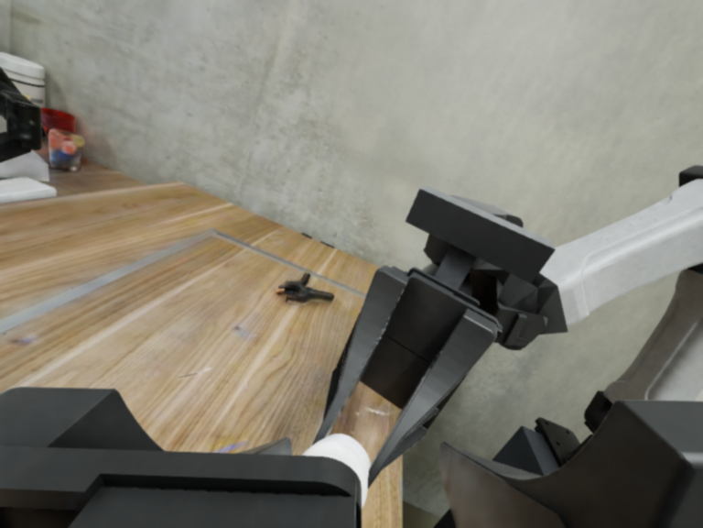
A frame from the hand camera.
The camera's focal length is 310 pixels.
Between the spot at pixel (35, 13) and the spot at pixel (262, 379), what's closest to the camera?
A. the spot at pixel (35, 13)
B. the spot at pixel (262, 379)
B
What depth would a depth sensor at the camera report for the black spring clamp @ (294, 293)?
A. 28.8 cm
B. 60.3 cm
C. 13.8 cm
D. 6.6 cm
B
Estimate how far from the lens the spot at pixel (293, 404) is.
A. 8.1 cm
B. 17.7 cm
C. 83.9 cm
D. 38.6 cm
D
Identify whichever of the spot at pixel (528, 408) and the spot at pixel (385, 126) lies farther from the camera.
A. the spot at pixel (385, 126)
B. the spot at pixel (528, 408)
B
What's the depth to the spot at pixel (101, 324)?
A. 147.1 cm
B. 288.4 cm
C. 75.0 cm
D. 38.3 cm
D
